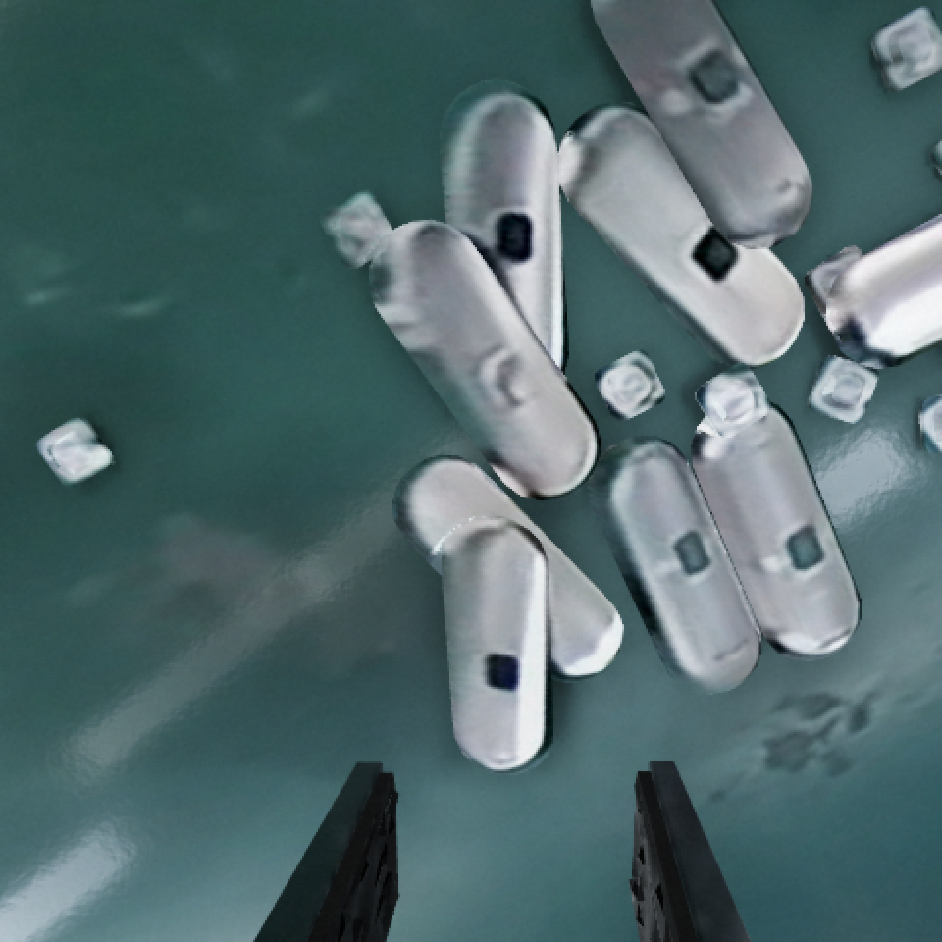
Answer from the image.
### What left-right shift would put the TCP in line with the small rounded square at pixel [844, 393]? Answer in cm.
right: 6 cm

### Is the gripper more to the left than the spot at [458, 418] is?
no

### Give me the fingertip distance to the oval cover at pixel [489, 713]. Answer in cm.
2 cm

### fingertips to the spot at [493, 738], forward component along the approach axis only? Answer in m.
0.02 m

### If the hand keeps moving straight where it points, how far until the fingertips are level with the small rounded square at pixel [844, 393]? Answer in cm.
2 cm

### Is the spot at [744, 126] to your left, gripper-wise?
no

